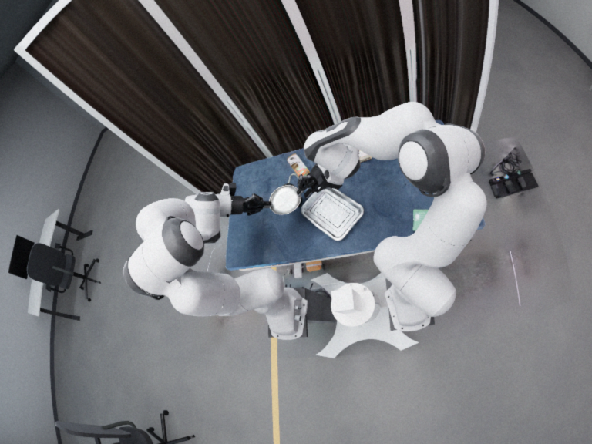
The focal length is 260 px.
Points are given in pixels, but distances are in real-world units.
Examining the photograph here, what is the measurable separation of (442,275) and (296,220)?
749 millimetres

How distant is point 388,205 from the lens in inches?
42.26

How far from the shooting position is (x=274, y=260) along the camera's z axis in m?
1.173

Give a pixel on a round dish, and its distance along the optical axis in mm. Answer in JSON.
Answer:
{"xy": [287, 195], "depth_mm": 1083}

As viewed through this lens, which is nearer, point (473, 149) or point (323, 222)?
point (473, 149)

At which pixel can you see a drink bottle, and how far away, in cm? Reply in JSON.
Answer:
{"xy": [294, 157], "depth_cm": 127.8}

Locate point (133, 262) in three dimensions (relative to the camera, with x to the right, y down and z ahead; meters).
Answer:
(-0.344, 0.086, 0.480)

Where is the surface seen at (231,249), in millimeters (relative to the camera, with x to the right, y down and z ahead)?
(-322, 137, 1283)

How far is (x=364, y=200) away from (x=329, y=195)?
0.167m

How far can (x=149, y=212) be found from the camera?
53.0 cm

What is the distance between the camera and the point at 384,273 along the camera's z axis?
2.098ft

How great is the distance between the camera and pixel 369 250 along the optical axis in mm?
1053

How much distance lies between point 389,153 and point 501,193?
1644 millimetres

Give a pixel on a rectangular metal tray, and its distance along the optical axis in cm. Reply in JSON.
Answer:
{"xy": [323, 214], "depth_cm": 116.8}

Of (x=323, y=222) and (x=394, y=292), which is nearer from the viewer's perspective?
(x=394, y=292)

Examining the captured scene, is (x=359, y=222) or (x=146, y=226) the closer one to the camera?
(x=146, y=226)

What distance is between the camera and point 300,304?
1.029 meters

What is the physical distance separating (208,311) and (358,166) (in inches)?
23.02

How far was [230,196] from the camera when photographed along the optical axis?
38.50 inches

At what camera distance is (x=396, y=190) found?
1.082 metres
